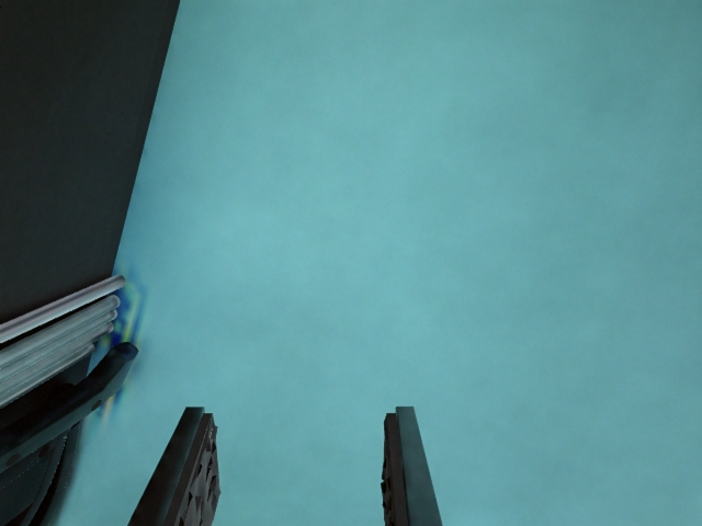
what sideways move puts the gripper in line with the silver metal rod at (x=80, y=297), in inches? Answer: 6.8 inches left
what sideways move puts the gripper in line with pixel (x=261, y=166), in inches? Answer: 1.9 inches left
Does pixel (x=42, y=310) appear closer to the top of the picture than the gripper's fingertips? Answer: yes
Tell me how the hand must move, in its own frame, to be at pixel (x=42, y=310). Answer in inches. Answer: 7.2 inches left, 3.5 inches down, 9.9 inches forward
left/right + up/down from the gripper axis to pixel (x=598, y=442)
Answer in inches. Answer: 6.7 inches right, 6.7 inches down
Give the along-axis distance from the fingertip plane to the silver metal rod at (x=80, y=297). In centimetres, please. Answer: 28.3 centimetres
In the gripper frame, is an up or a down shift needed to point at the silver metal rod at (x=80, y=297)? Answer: down
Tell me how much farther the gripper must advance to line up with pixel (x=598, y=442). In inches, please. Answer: 8.9 inches
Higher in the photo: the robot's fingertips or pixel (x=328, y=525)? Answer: the robot's fingertips
